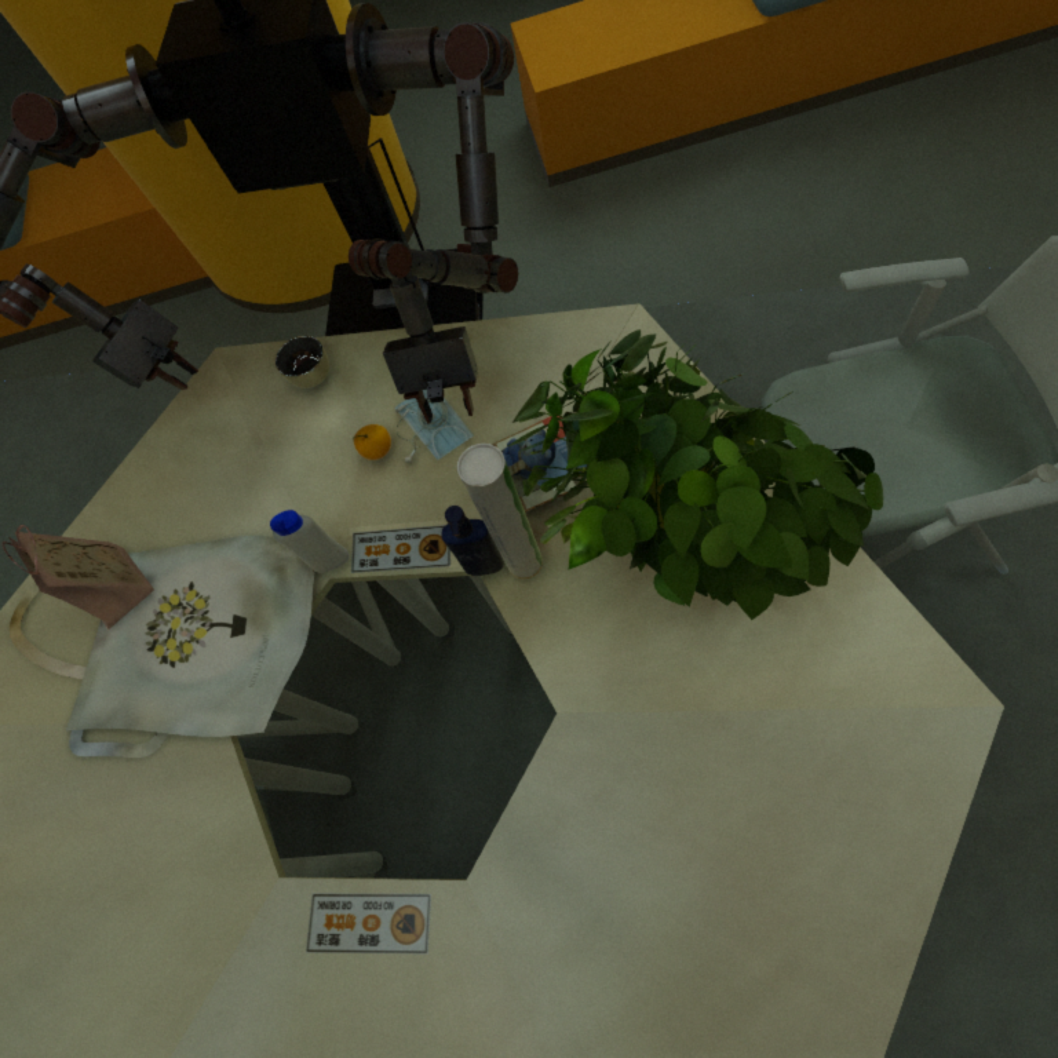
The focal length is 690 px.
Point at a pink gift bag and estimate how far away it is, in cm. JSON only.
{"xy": [115, 591], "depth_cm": 134.7}
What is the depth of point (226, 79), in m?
1.255
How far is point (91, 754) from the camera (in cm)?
128.3
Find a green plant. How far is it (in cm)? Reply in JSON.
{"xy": [692, 522], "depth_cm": 91.2}
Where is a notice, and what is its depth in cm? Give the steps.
Pixel: (398, 922)
Endpoints: (308, 922), (429, 924)
Size in pixels = sqrt((429 - 308)**2 + (924 - 922)**2) = 121 px
Actual size ~ 20.1 cm
Depth = focal length * actual size / size in pixels = 690 * 20.1 / 121 = 114.6 cm
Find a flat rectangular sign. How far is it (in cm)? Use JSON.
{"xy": [368, 547], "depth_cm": 137.3}
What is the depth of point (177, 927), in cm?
114.5
